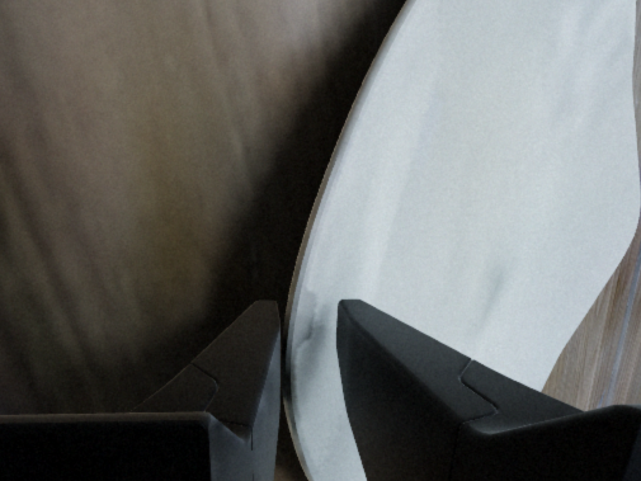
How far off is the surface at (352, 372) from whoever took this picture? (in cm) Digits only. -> 9.5
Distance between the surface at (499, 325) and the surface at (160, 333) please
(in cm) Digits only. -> 17.2
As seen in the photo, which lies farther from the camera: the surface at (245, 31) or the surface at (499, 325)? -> surface at (499, 325)
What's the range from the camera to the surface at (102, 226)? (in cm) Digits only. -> 9.2
